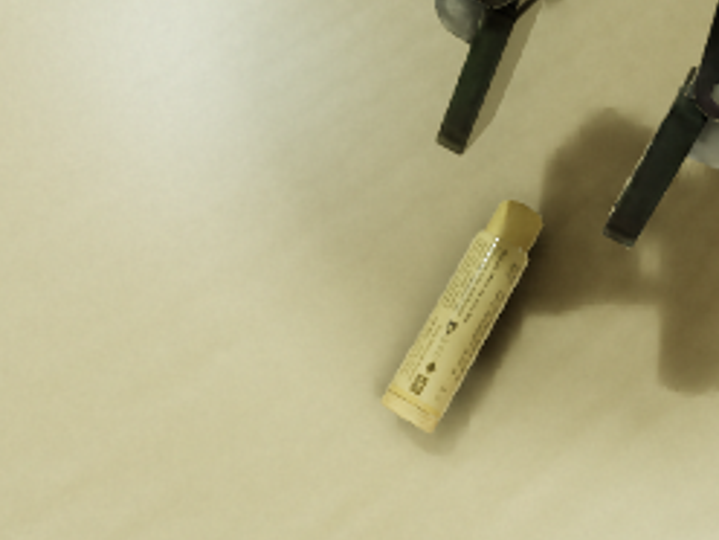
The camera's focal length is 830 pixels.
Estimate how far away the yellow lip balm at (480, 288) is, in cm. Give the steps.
True span ≈ 6.4 cm
Opposite edges: (406, 417), (528, 206)
Span in the image = √((528 - 406)² + (417 - 206)²) = 244 px
Distance from the camera = focal length · true span / span in the image = 830 · 6.4 / 244 = 21.8 cm
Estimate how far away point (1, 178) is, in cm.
25.0
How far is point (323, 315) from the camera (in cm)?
23.5
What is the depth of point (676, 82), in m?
0.252
